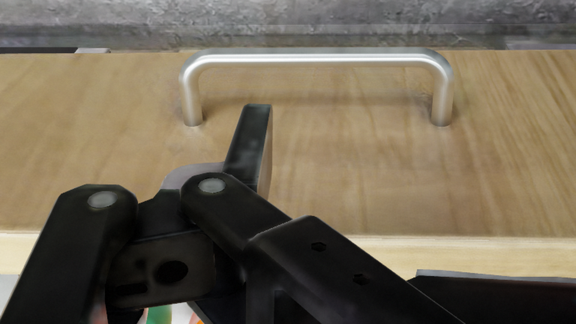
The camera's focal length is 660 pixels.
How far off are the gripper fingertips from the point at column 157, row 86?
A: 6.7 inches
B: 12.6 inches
A
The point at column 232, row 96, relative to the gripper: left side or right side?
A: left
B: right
A
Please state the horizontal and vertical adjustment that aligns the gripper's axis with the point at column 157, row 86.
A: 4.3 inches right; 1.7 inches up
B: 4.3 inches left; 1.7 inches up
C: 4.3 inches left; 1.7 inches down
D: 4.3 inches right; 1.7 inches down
C
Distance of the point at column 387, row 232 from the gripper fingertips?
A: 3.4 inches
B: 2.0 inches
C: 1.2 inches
B
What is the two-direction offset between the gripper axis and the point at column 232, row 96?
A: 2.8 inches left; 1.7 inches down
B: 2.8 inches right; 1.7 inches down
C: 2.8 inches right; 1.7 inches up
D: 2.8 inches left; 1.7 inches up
A
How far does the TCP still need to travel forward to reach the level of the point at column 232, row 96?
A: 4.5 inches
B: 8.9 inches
A
